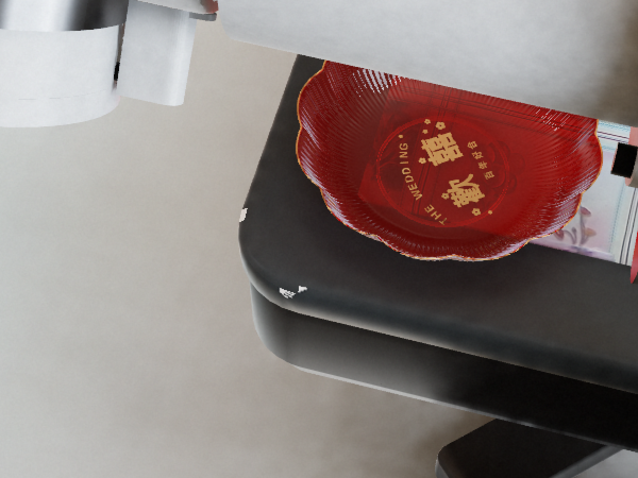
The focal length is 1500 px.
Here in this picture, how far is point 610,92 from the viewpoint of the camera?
16.84 inches

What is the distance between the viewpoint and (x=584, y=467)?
1654mm

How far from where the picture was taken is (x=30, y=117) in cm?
46.9

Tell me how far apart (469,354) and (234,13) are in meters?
0.59

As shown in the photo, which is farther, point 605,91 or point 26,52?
point 26,52

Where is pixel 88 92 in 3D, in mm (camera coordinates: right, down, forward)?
(-74, -47, 482)

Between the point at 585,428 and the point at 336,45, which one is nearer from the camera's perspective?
the point at 336,45

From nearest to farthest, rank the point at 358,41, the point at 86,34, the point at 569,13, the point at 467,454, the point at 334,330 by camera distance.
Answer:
the point at 569,13, the point at 358,41, the point at 86,34, the point at 334,330, the point at 467,454

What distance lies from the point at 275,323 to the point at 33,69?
1.948 ft

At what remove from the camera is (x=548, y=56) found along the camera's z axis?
1.383 feet

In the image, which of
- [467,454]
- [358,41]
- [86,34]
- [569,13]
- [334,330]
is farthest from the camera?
[467,454]

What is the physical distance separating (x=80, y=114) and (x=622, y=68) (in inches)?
6.88

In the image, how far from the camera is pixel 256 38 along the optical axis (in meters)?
0.46

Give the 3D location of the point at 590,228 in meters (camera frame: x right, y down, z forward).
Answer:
(0.184, -0.007, 1.009)

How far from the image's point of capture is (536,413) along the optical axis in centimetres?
104.8

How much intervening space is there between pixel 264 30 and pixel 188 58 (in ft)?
0.16

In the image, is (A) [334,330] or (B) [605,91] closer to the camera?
(B) [605,91]

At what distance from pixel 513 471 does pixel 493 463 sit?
22mm

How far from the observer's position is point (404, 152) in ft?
3.40

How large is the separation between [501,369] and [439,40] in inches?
23.72

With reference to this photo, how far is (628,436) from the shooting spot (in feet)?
3.41

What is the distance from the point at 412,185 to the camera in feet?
3.35

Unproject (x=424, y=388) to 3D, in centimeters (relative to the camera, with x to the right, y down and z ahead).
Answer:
(7.5, 10.6, 106.1)
